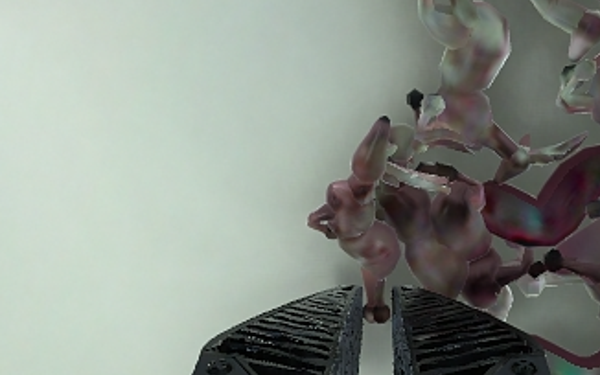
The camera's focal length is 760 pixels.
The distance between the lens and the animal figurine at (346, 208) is 6.4 in.
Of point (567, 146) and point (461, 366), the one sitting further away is point (567, 146).
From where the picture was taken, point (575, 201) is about 6.6 in away.
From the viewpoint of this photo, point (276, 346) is 5.8 in away.
